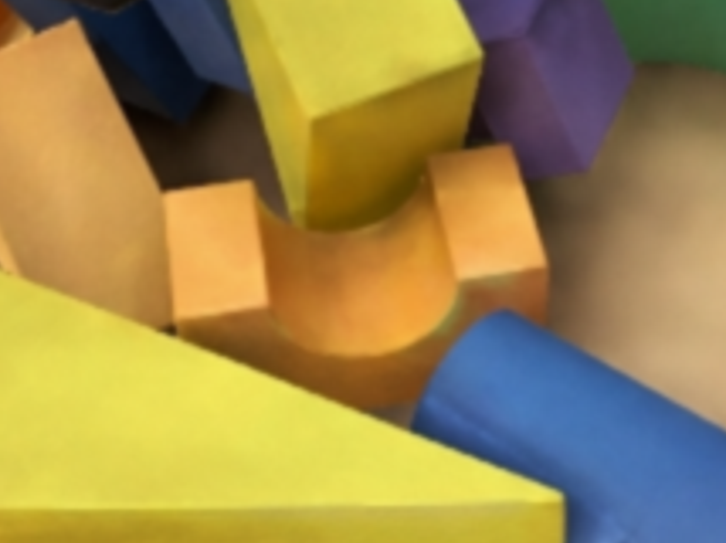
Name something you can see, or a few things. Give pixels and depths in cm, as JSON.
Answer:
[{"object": "blue cylinder block", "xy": [642, 507], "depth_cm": 28.8}]

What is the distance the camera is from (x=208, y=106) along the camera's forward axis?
16.74 inches

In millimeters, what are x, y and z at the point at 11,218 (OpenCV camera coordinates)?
(-78, -12, 363)

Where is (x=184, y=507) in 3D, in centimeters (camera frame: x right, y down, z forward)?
(-3.2, 4.3, 29.4)

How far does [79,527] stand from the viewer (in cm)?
30.1

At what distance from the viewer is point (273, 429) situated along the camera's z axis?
0.304 metres

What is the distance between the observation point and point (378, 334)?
1.118 ft

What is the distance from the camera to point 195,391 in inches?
12.28

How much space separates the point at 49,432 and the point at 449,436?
7.6 centimetres

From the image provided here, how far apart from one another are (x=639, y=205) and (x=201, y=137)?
0.114m

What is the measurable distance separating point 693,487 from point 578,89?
0.329 ft

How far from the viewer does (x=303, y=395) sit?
309 mm

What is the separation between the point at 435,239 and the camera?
1.120ft

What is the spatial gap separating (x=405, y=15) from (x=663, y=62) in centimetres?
12.4

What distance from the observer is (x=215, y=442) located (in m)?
0.303
